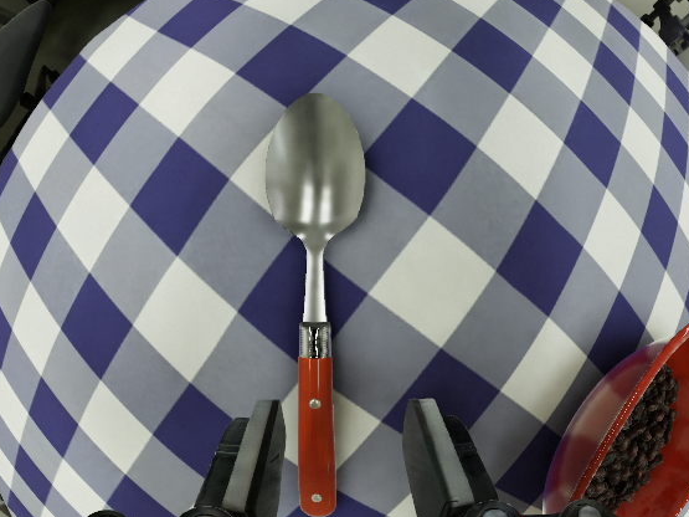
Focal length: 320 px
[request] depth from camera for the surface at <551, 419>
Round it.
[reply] 0.14 m
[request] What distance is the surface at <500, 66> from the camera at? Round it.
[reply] 0.15 m
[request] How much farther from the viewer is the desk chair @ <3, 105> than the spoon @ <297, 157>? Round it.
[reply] 0.28 m
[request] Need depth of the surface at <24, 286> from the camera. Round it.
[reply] 0.13 m
